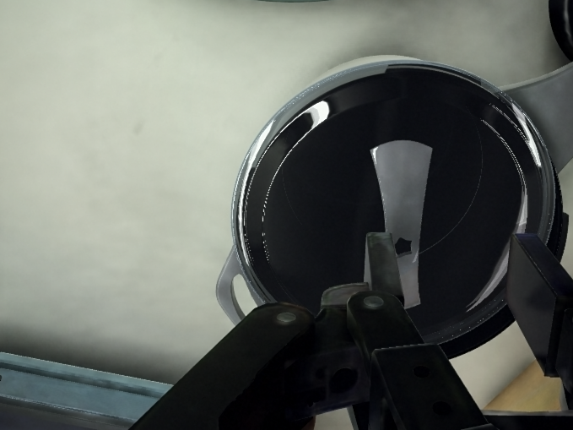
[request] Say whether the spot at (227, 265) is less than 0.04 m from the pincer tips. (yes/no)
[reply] No.
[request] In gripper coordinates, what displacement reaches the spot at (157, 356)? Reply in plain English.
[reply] It's 0.13 m left, 0.12 m down and 0.12 m forward in the gripper's frame.
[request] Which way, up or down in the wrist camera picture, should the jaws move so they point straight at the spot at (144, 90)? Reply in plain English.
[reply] I'd say up.
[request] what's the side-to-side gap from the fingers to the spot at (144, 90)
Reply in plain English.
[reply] From here, 0.12 m left.
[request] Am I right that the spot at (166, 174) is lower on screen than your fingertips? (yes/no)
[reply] No.
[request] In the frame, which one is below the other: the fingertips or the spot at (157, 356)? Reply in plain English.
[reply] The spot at (157, 356) appears below the fingertips in the frame.
